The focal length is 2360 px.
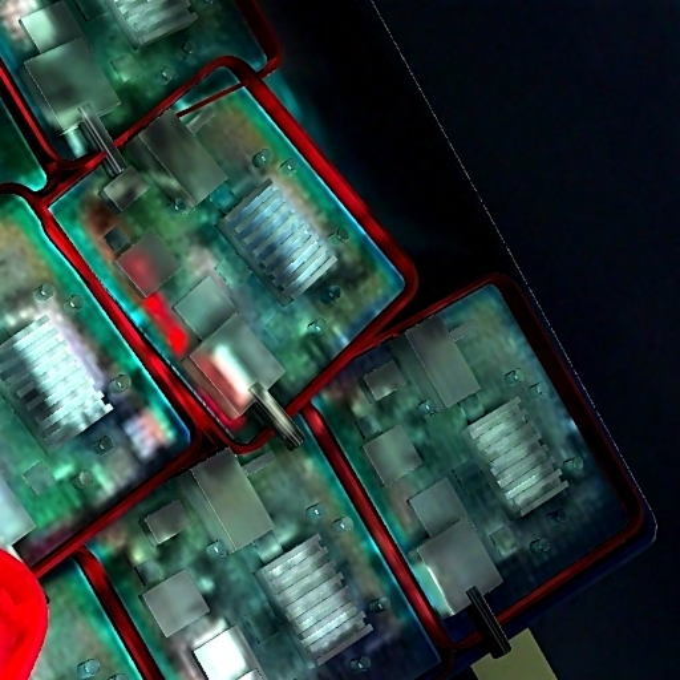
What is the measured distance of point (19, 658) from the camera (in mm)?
463

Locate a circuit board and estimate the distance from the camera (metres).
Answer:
[278, 246], 0.958 metres

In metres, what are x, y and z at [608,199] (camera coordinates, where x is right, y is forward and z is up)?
(0.188, 1.649, 0.098)

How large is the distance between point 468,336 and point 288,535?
0.131 metres

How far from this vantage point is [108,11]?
0.961m

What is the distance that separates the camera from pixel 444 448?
0.985 metres

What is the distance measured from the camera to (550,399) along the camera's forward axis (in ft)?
3.350

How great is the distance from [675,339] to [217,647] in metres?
0.800

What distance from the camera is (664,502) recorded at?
1591 millimetres

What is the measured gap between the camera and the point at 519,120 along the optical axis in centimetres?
163.0

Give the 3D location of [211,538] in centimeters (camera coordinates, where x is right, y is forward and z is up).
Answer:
(-5.0, 91.6, -7.7)

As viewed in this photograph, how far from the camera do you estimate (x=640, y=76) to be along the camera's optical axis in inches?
66.99

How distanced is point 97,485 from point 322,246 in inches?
5.80

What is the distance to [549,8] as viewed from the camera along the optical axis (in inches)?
65.99

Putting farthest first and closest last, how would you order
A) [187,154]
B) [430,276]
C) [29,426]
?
[430,276] > [187,154] > [29,426]

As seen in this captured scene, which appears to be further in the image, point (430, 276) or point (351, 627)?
point (430, 276)

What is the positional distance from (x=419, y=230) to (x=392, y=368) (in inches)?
4.27

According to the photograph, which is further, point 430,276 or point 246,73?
point 430,276
